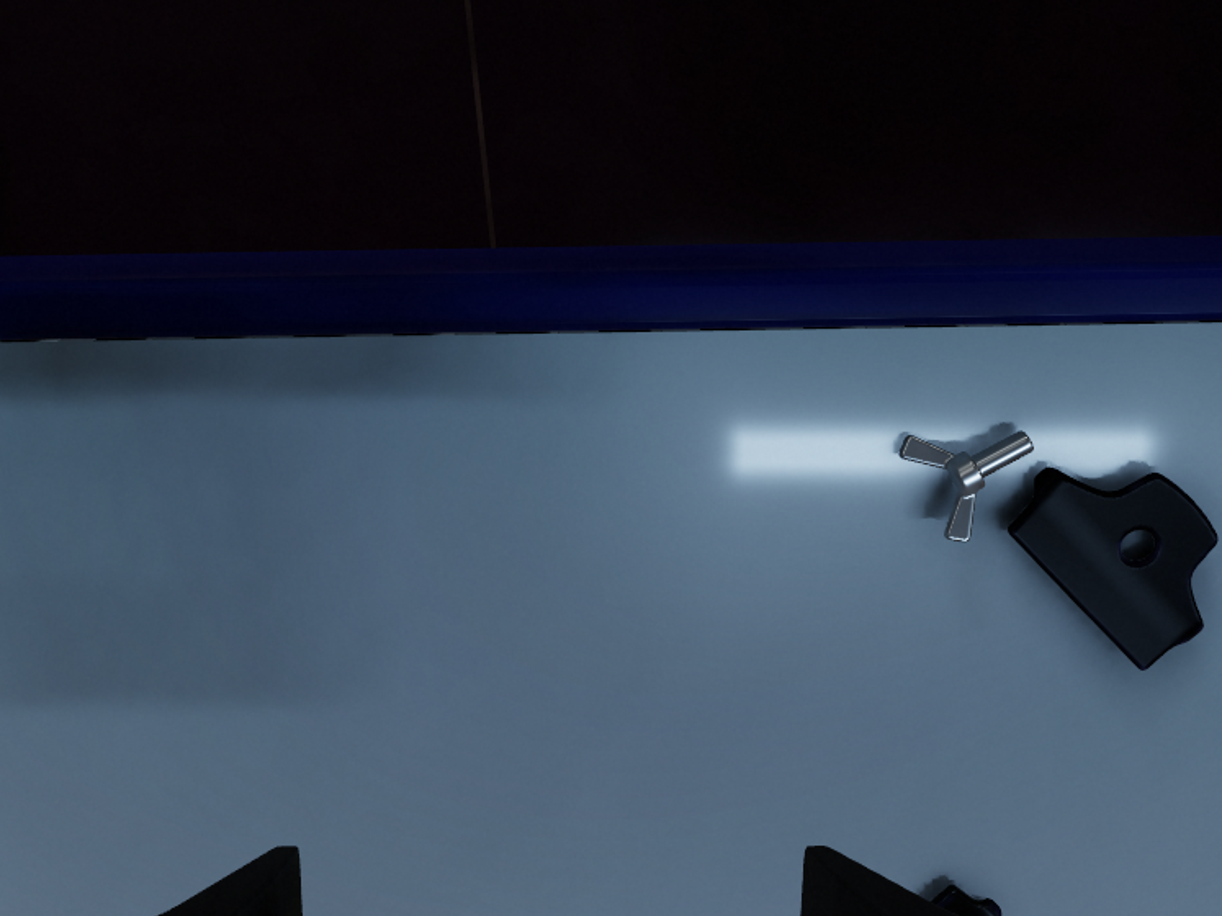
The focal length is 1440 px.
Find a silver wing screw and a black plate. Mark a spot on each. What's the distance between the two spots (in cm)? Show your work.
Silver wing screw: pixel (961, 529), depth ≈ 29.0 cm
Black plate: pixel (1183, 535), depth ≈ 29.3 cm
Difference across the image ≈ 4.6 cm
Depth difference = 29.3 - 29.0 = 0.3 cm
Distance = √(difference across the image² + depth difference²) = √(4.6² + 0.3²) = 4.6 cm
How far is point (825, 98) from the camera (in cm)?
103.7
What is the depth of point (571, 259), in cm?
30.3
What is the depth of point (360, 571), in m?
0.302
